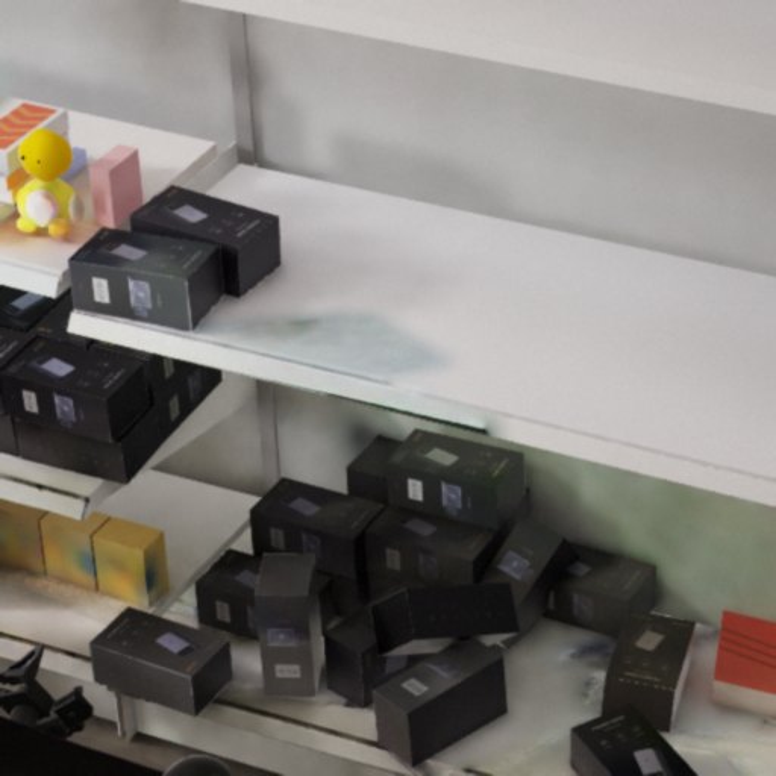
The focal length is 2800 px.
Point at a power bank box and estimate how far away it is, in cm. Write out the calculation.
Location: (203, 664)
Edges: (94, 638), (227, 683)
Size in pixels = √((227 - 94)² + (683 - 638)²) = 140 px
Actual size ≈ 20.5 cm
Depth = focal length · actual size / size in pixels = 2800 · 20.5 / 140 = 410.0 cm
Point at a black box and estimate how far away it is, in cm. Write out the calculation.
Location: (161, 293)
Edges: (68, 266), (224, 290)
Size in pixels = √((224 - 68)² + (290 - 266)²) = 158 px
Actual size ≈ 21.1 cm
Depth = focal length · actual size / size in pixels = 2800 · 21.1 / 158 = 373.9 cm
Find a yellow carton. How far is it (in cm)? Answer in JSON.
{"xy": [67, 567], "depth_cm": 429.4}
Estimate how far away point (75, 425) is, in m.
3.968
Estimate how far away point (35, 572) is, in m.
4.335
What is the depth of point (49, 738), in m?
3.544
